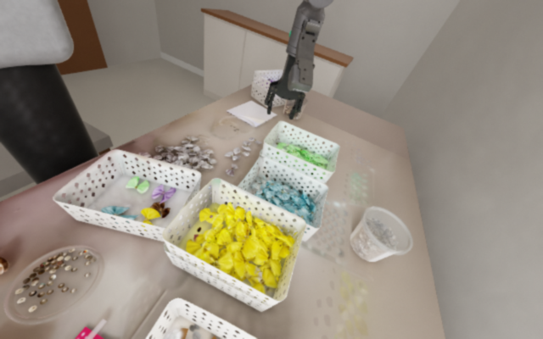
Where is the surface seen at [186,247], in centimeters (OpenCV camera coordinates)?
(-13.5, 12.3, 30.8)

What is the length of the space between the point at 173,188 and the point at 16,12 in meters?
0.331

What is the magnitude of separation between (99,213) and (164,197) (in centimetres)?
10.8

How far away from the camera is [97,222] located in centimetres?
32.7

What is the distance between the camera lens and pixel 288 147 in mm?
547

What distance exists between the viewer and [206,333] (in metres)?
0.272

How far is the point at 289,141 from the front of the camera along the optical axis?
57.7 centimetres

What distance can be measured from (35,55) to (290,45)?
0.431 meters

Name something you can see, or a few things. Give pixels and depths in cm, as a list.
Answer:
- white basket [119,196]: 38.4 cm
- small round beads [40,271]: 27.3 cm

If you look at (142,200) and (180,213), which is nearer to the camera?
(180,213)

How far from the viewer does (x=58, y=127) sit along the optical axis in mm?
386

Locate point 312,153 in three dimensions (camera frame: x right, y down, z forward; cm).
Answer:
(12.1, -4.6, 57.4)

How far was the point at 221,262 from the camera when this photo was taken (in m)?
0.297

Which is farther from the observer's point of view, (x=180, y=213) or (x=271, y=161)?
(x=271, y=161)

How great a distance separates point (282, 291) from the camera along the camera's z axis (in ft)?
0.871

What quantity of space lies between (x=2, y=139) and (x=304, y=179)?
1.940ft

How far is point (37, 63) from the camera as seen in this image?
321 millimetres

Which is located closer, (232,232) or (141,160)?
(232,232)
